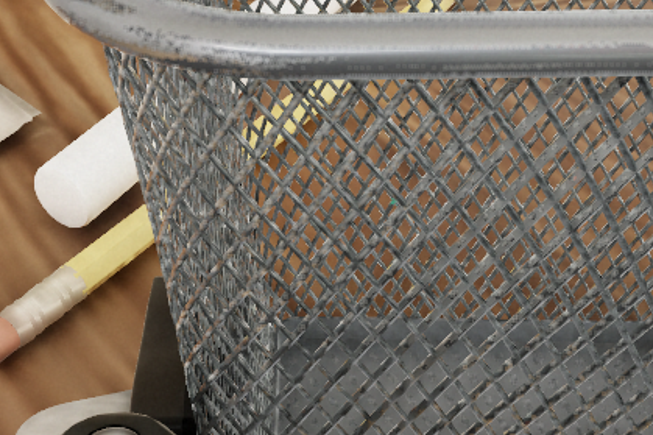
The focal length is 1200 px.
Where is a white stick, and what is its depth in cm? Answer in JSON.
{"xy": [112, 169], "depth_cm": 23.3}
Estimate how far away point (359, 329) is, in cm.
19.9
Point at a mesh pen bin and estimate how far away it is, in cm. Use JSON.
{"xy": [477, 379], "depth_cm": 19.2}
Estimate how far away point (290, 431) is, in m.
0.105
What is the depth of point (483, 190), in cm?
24.3
